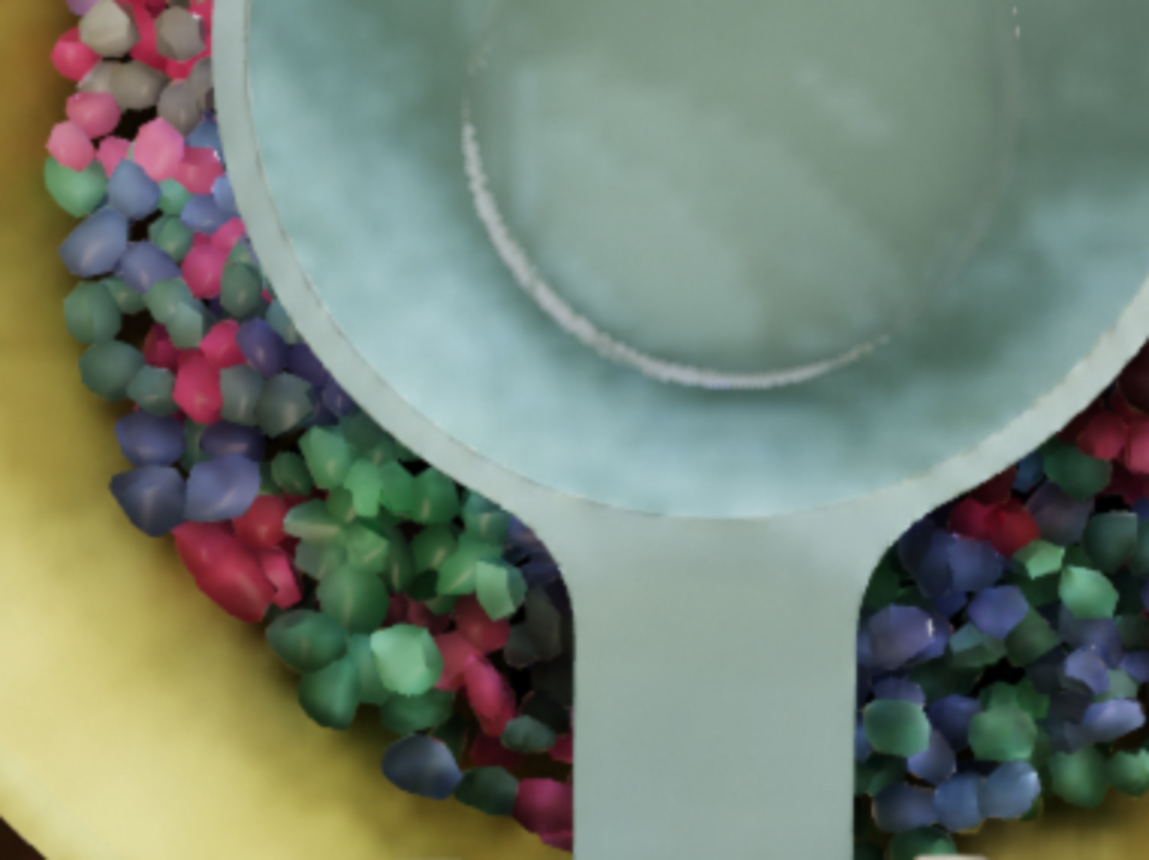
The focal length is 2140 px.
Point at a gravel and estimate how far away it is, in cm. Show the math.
Location: (257, 360)
Edges: (139, 127), (242, 515)
Span in pixels = sqrt((242 - 139)^2 + (515 - 127)^2) = 401 px
Actual span ≈ 3.6 cm
Distance from the camera = focal length * actual span / span in pixels = 2140 * 3.6 / 401 = 19.2 cm
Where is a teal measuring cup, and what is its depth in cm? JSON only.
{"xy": [966, 149], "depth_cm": 19.8}
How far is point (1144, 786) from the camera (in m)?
0.197
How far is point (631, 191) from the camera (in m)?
0.200
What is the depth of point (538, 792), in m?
0.204
